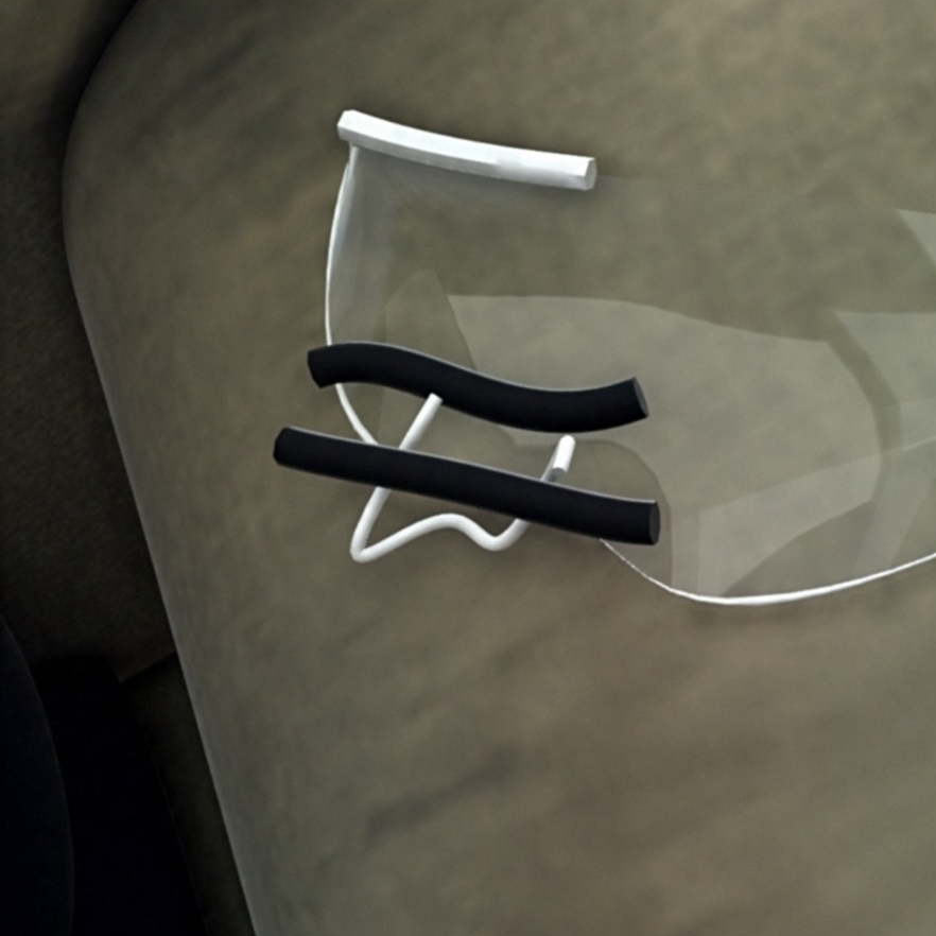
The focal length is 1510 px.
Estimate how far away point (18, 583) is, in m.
0.448
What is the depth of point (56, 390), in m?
0.401
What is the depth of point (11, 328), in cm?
37.7
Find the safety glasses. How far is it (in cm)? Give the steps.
Location: (797, 340)
Endpoints: (658, 584), (727, 189)
Size in pixels = √((727 - 658)² + (584 - 189)²) = 401 px
True size ≈ 6.8 cm
Depth = focal length × true size / size in pixels = 1510 × 6.8 / 401 = 25.6 cm
